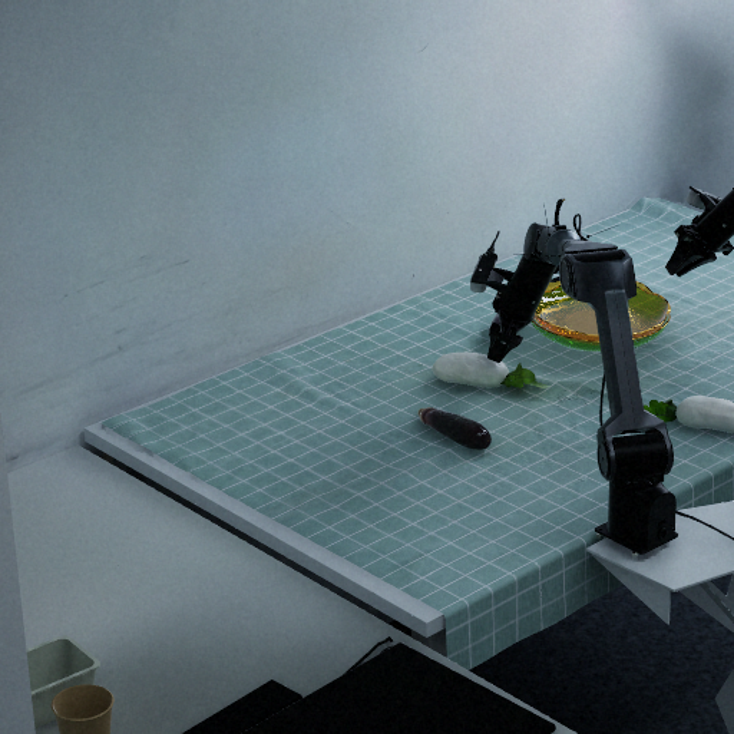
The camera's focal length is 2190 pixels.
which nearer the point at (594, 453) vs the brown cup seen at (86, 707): brown cup seen at (86, 707)
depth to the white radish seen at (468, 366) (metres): 3.58
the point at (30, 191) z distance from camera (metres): 3.30
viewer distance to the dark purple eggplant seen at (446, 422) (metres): 3.42
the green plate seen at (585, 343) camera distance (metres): 3.66
